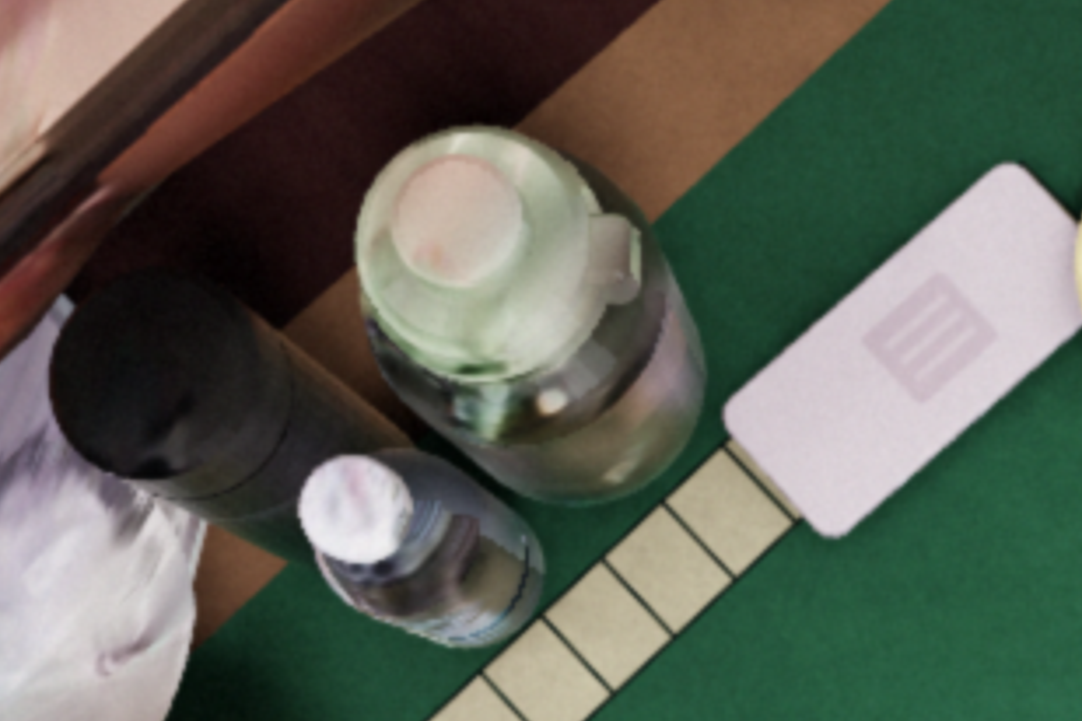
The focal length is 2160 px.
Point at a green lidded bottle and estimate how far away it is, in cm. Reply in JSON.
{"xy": [618, 355], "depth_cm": 67.5}
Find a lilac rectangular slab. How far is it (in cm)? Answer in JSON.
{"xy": [1020, 250], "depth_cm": 82.4}
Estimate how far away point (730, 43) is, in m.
0.85
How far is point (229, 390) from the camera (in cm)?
63.8
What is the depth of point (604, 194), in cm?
67.6
